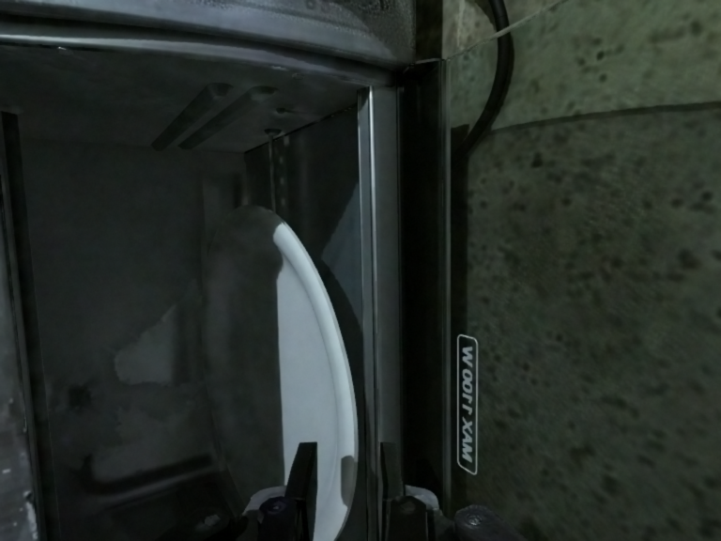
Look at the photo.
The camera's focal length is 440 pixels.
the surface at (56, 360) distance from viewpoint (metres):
0.327
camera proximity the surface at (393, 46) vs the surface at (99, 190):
surface at (393, 46)
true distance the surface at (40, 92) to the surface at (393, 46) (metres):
0.156
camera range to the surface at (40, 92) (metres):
0.193
